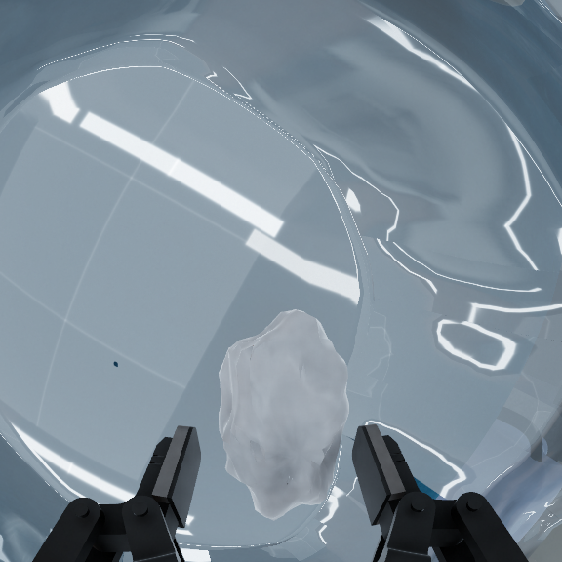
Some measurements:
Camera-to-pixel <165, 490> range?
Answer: Around 7.1 centimeters
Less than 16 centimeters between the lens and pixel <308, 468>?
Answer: Yep
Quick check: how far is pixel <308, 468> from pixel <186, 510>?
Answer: Around 4.7 centimeters
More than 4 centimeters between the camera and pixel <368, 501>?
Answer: Yep
